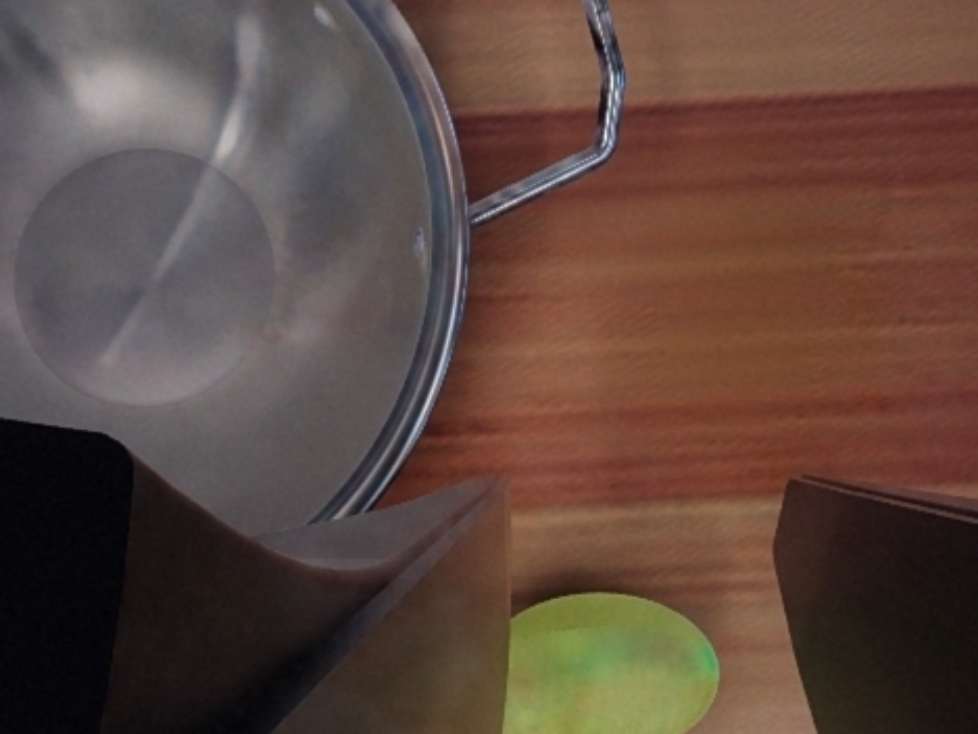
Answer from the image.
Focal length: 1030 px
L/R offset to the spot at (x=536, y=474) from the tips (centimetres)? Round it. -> 1 cm left
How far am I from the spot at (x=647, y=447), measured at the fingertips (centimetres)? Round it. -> 4 cm
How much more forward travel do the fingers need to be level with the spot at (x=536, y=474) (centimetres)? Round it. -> 3 cm
